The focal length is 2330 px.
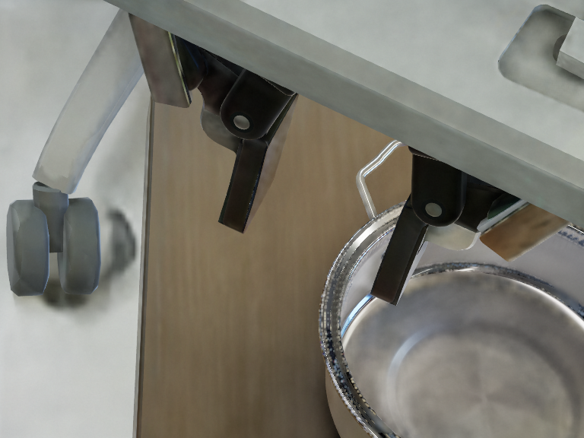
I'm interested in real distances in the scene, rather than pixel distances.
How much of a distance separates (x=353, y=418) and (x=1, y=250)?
3.003 feet

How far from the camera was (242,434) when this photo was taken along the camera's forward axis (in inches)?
24.30

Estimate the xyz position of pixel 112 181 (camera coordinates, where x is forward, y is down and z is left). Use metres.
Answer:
(1.544, -0.025, 0.119)

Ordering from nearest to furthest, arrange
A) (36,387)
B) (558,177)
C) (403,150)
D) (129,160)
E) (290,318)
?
(558,177) < (290,318) < (403,150) < (36,387) < (129,160)

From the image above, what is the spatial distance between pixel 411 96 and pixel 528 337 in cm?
26.1

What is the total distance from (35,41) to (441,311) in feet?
3.25

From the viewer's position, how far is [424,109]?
39.8 centimetres

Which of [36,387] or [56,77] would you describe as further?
[56,77]

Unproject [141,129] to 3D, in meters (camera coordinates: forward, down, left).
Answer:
(1.574, -0.060, 0.101)

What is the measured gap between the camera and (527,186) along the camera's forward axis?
406 millimetres

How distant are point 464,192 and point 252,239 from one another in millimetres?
121

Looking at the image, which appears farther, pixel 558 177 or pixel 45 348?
pixel 45 348

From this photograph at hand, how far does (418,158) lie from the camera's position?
0.54 m

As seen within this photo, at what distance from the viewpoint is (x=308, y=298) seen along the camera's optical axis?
648 mm

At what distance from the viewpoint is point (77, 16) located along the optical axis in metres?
1.63

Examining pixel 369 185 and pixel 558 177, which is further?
pixel 369 185

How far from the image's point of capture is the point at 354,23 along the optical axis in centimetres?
40.0

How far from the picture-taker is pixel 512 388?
2.093 feet

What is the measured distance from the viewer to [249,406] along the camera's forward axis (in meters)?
0.62

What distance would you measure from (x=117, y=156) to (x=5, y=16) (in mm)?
141

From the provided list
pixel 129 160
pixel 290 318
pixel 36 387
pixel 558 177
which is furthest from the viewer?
pixel 129 160

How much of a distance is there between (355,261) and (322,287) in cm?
3.3

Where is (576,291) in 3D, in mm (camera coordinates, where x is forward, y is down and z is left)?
(653, 20, -80)
